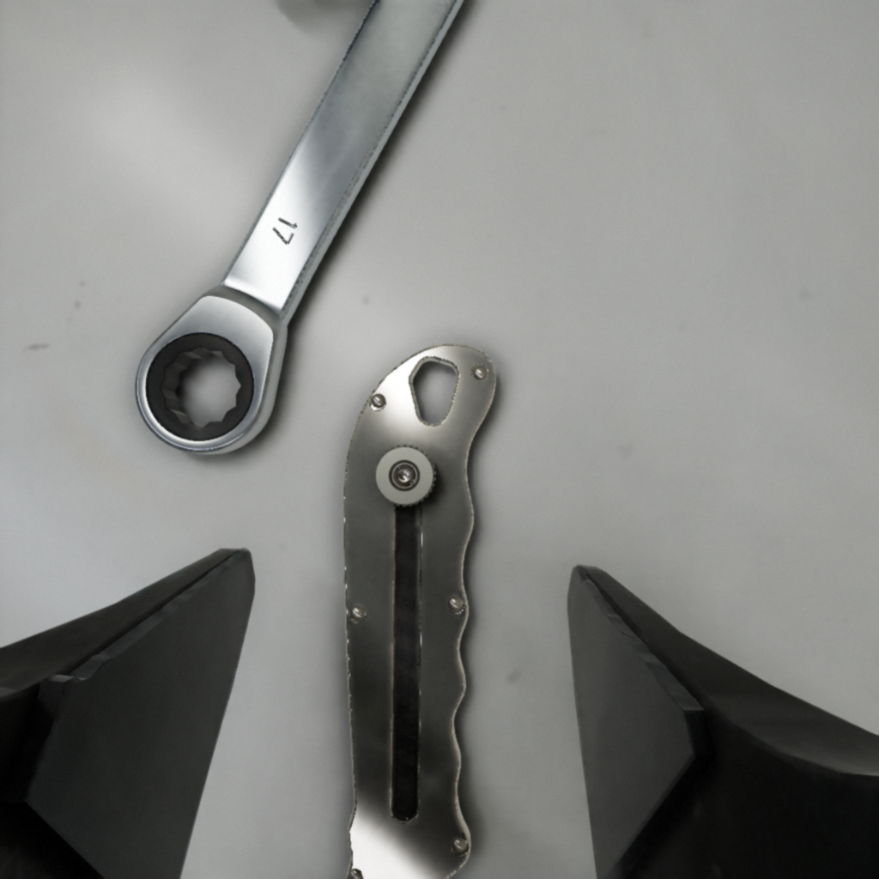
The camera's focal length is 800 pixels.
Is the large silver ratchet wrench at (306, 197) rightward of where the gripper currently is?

nope

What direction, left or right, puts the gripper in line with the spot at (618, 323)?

right

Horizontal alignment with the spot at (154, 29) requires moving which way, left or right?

left

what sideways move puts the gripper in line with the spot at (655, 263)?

56 mm to the right

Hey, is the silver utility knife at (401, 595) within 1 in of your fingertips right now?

nope

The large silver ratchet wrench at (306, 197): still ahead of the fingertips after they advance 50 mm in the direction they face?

yep

